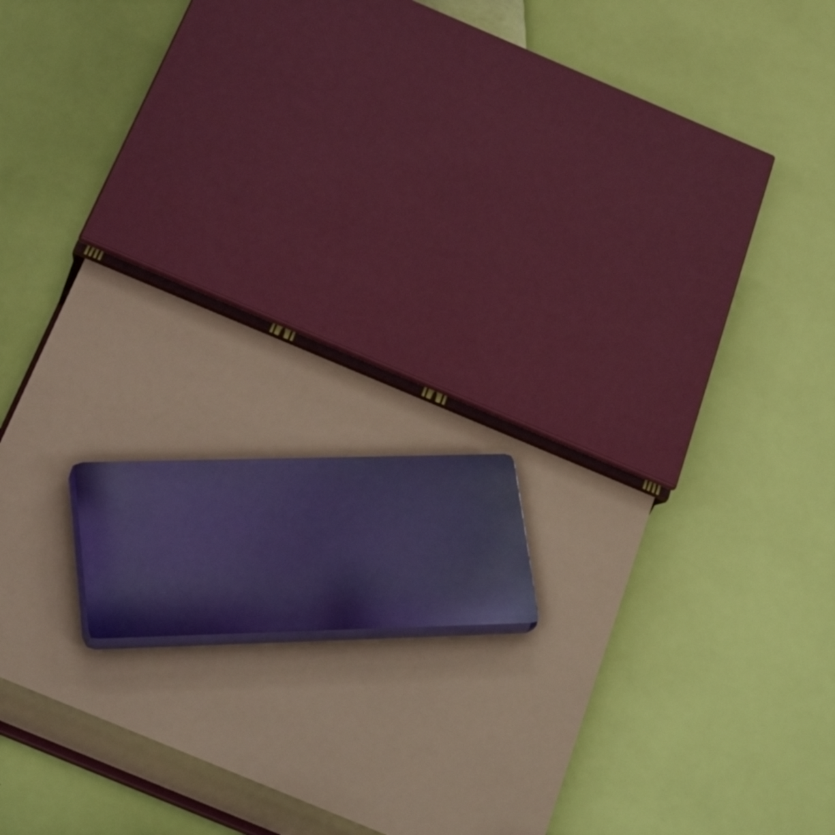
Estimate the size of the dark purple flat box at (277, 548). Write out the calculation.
Physical span ≈ 15.0 cm
Edges: (75, 556), (526, 539)
Span in pixels = √((526 − 75)² + (556 − 539)²) = 451 px
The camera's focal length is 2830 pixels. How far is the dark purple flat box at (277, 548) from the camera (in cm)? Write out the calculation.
Distance from the camera = focal length × physical span ÷ span in pixels = 2830 × 15.0 ÷ 451 = 94.1 cm
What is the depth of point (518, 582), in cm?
93.3
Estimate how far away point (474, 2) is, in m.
1.068
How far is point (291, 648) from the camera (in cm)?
91.8
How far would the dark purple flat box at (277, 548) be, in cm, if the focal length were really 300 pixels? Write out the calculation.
Distance from the camera = focal length × physical span ÷ span in pixels = 300 × 15.0 ÷ 451 = 10.0 cm
